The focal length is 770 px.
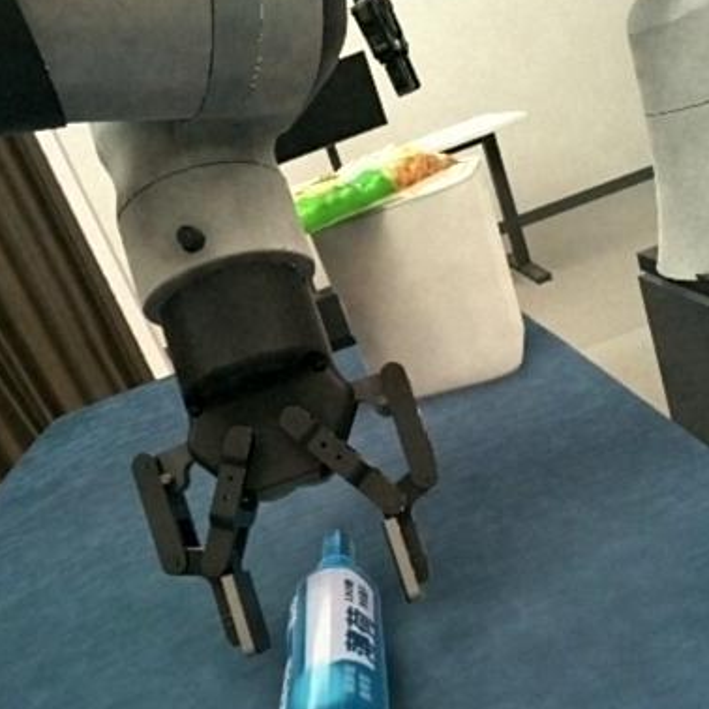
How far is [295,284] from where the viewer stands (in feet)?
1.191

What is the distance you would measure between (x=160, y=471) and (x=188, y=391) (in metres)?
0.043

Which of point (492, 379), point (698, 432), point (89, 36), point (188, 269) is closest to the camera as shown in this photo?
point (89, 36)

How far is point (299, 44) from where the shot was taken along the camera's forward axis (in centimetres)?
31.3

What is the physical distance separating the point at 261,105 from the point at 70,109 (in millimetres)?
79

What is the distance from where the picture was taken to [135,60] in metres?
0.289

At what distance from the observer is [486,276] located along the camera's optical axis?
0.607 meters

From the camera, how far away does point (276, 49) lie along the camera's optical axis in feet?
1.017

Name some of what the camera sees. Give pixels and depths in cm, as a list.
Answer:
- blue spray bottle (327, 691): 29.0 cm

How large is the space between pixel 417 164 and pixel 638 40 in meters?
0.211

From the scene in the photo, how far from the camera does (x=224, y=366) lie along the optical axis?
33.9 centimetres

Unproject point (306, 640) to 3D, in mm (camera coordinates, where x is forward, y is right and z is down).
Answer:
(325, -21, 123)

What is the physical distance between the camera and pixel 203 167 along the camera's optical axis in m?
0.355

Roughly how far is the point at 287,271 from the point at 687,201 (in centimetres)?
42.8

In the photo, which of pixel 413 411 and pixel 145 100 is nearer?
pixel 145 100

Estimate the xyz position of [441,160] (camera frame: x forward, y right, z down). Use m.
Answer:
(0.609, 0.069, -0.152)

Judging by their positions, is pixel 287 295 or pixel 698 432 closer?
pixel 287 295

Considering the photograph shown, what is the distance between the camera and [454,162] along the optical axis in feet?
2.015
